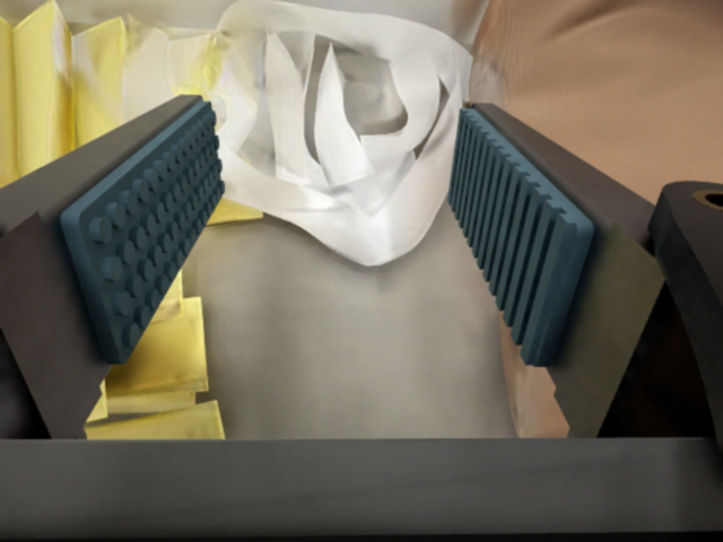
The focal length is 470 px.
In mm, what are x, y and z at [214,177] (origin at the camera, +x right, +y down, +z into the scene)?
(-32, -20, 102)

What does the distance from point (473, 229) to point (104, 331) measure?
0.065 meters

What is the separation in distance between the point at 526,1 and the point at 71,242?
0.205 metres

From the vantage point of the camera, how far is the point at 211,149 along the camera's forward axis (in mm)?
99

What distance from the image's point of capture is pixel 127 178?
6.2 centimetres

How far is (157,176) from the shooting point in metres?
0.070

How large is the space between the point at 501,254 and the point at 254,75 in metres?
0.196

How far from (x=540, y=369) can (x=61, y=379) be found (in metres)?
0.158

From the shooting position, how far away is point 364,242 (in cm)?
19.9

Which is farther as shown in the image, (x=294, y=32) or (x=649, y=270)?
(x=294, y=32)

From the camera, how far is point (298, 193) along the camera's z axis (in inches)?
7.41

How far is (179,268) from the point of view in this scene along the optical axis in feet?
0.272

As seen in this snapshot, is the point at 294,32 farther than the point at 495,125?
Yes

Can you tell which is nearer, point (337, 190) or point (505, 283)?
point (505, 283)

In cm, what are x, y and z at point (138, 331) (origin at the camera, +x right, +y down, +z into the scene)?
(-3.0, 0.8, 6.4)

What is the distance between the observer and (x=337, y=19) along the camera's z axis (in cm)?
22.8

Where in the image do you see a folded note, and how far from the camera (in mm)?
[46, 143], 179 mm

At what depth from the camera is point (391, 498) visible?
23 mm
